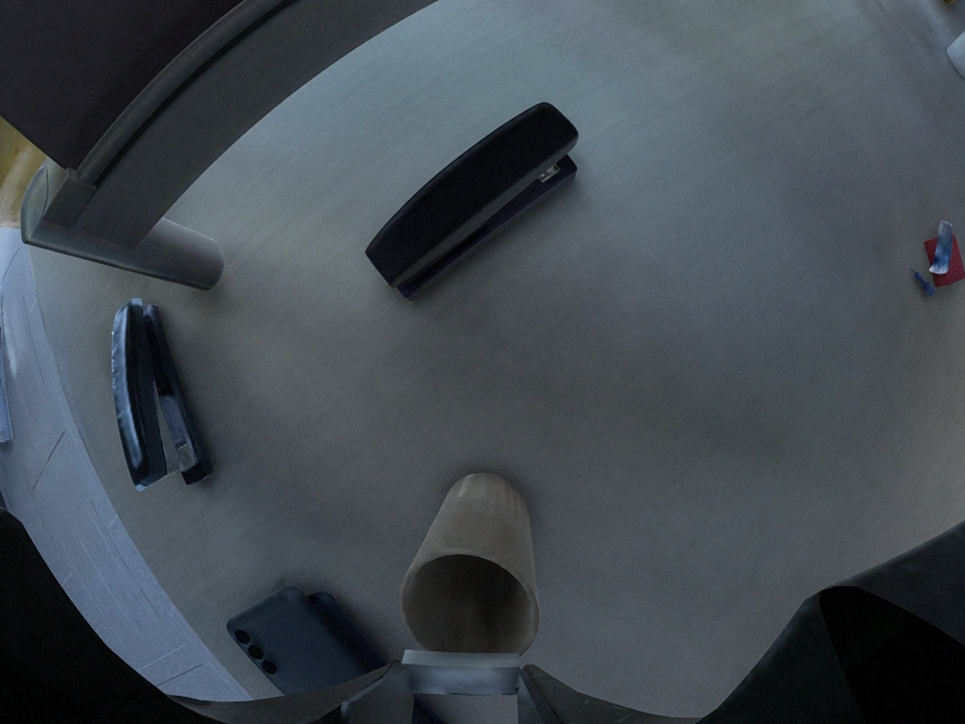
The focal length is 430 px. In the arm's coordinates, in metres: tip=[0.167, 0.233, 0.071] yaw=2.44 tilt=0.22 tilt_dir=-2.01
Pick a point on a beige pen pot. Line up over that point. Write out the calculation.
Beige pen pot: at (466, 586)
Where the gripper would land: (485, 517)
Error right in the picture ≈ -0.006 m
Error up in the picture ≈ -0.026 m
Picture right, in the arm's axes = (cos(yaw), sin(yaw)) = (cos(2.44), sin(2.44)) = (-0.764, 0.645)
Picture up, in the arm's axes = (-sin(yaw), cos(yaw)) = (-0.645, -0.764)
Move = error right * picture right + error up * picture up = -0.006 * (-0.764, 0.645) + (-0.026) * (-0.645, -0.764) = (0.021, 0.016) m
New position = tip + move = (0.167, 0.233) + (0.021, 0.016) = (0.188, 0.249) m
Distance to move = sqrt(0.021^2 + 0.016^2) = 0.026 m
Already lined up (within 0.02 m)? 0.026 >= 0.02, so no
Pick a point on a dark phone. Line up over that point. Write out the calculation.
Dark phone: at (345, 627)
Where the gripper would land: (485, 517)
Error right in the picture ≈ -0.088 m
Error up in the picture ≈ -0.085 m
Picture right, in the arm's axes = (cos(yaw), sin(yaw)) = (cos(2.44), sin(2.44)) = (-0.764, 0.645)
Picture up, in the arm's axes = (-sin(yaw), cos(yaw)) = (-0.645, -0.764)
Move = error right * picture right + error up * picture up = -0.088 * (-0.764, 0.645) + (-0.085) * (-0.645, -0.764) = (0.122, 0.008) m
New position = tip + move = (0.167, 0.233) + (0.122, 0.008) = (0.289, 0.241) m
Distance to move = sqrt(0.122^2 + 0.008^2) = 0.122 m
Already lined up (within 0.02 m)? 0.122 >= 0.02, so no
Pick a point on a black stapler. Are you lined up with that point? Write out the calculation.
Black stapler: at (163, 418)
Where the gripper would land: (485, 517)
Error right in the picture ≈ -0.204 m
Error up in the picture ≈ 0.046 m
Picture right, in the arm's axes = (cos(yaw), sin(yaw)) = (cos(2.44), sin(2.44)) = (-0.764, 0.645)
Picture up, in the arm's axes = (-sin(yaw), cos(yaw)) = (-0.645, -0.764)
Move = error right * picture right + error up * picture up = -0.204 * (-0.764, 0.645) + 0.046 * (-0.645, -0.764) = (0.126, -0.167) m
New position = tip + move = (0.167, 0.233) + (0.126, -0.167) = (0.293, 0.066) m
Distance to move = sqrt(0.126^2 + (-0.167)^2) = 0.209 m
Lined up (within 0.02 m)? 0.209 >= 0.02, so no
